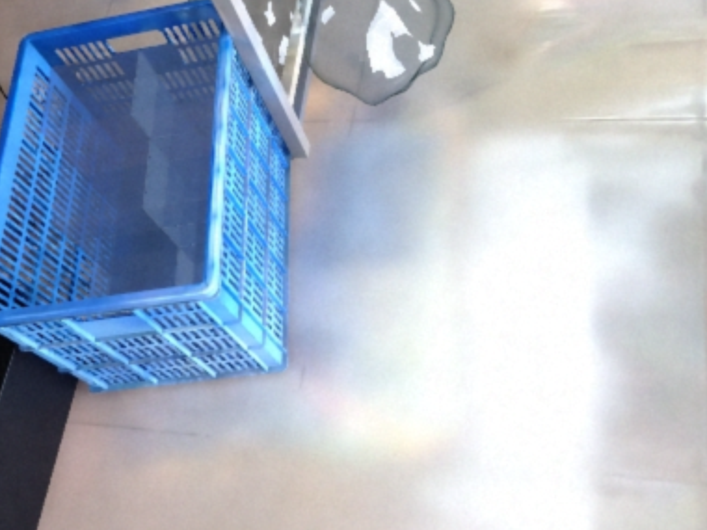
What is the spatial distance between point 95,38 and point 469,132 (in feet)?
2.718

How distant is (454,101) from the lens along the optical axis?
5.774ft

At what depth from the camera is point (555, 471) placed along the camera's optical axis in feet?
4.289

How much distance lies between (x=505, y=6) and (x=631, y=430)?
3.617 feet

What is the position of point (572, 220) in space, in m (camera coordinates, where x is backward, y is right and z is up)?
(-1.540, 0.464, 0.093)

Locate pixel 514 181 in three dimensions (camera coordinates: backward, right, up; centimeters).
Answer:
(-161.8, 35.6, 18.3)

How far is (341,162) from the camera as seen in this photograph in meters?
1.754

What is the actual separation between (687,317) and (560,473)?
1.297 ft

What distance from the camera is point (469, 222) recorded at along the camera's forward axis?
1.597 m

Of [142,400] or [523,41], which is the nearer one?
[142,400]

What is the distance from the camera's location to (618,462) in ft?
4.227

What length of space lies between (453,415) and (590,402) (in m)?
0.262

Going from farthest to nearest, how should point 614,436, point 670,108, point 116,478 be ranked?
point 670,108, point 116,478, point 614,436

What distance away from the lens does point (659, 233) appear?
1.479 metres

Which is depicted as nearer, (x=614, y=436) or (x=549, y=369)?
(x=614, y=436)

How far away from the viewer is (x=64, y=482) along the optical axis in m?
1.535

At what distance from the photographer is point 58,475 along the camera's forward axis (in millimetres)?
1546
